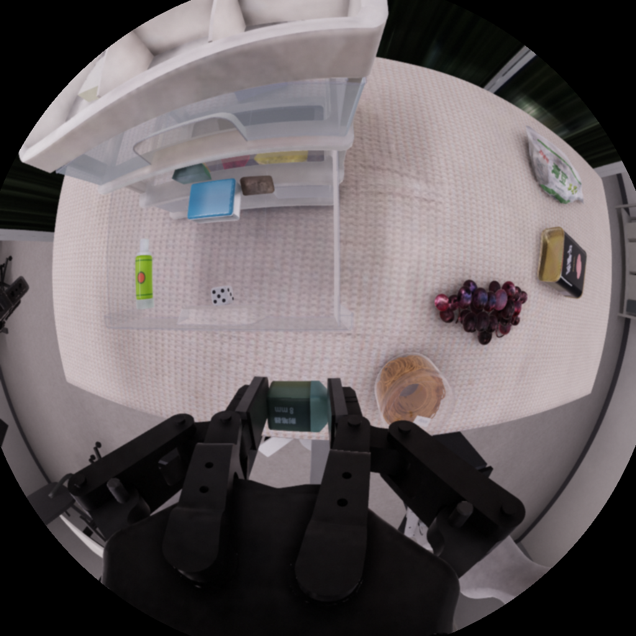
the small blue-topped box at (207, 195)-the small green box at (290, 405) closer to camera - The small green box.
sensor-to-black meat can at (569, 282) distance - 207 mm.
camera depth of point (361, 305) - 266 mm.
point (394, 213) camera range - 248 mm.
